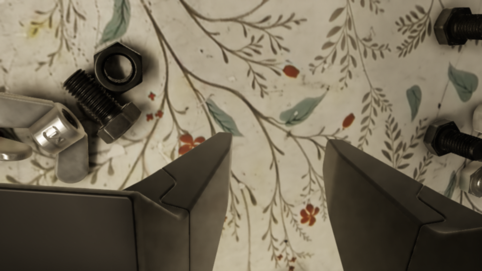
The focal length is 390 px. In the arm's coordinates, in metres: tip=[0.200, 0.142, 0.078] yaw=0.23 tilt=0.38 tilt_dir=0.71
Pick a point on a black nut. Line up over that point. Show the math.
Black nut: pixel (108, 50)
Where the gripper would land: (200, 92)
Error right in the picture: about -0.044 m
Error up in the picture: about 0.022 m
Picture right, in the arm's axes = (cos(yaw), sin(yaw)) = (cos(0.23), sin(0.23)) = (0.974, 0.228)
Picture up, in the arm's axes = (-sin(yaw), cos(yaw)) = (-0.228, 0.974)
Move = error right * picture right + error up * picture up = -0.044 * (0.974, 0.228) + 0.022 * (-0.228, 0.974) = (-0.048, 0.011) m
Target = tip + move = (0.200, 0.142) + (-0.048, 0.011) = (0.152, 0.153) m
Length of the move = sqrt((-0.048)^2 + 0.011^2) = 0.049 m
Lined up before moving (within 0.02 m)? 0.049 >= 0.02, so no
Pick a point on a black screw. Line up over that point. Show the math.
Black screw: pixel (109, 133)
Where the gripper would land: (200, 92)
Error right in the picture: about -0.045 m
Error up in the picture: about -0.014 m
Picture right, in the arm's axes = (cos(yaw), sin(yaw)) = (cos(0.23), sin(0.23)) = (0.974, 0.228)
Picture up, in the arm's axes = (-sin(yaw), cos(yaw)) = (-0.228, 0.974)
Move = error right * picture right + error up * picture up = -0.045 * (0.974, 0.228) + (-0.014) * (-0.228, 0.974) = (-0.041, -0.024) m
Target = tip + move = (0.200, 0.142) + (-0.041, -0.024) = (0.159, 0.118) m
Length of the move = sqrt((-0.041)^2 + (-0.024)^2) = 0.048 m
Lined up before moving (within 0.02 m)? 0.048 >= 0.02, so no
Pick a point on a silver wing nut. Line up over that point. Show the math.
Silver wing nut: pixel (61, 139)
Where the gripper would land: (200, 92)
Error right in the picture: about -0.066 m
Error up in the picture: about -0.017 m
Picture right, in the arm's axes = (cos(yaw), sin(yaw)) = (cos(0.23), sin(0.23)) = (0.974, 0.228)
Picture up, in the arm's axes = (-sin(yaw), cos(yaw)) = (-0.228, 0.974)
Move = error right * picture right + error up * picture up = -0.066 * (0.974, 0.228) + (-0.017) * (-0.228, 0.974) = (-0.060, -0.032) m
Target = tip + move = (0.200, 0.142) + (-0.060, -0.032) = (0.140, 0.110) m
Length of the move = sqrt((-0.060)^2 + (-0.032)^2) = 0.068 m
Lined up before moving (within 0.02 m)? 0.068 >= 0.02, so no
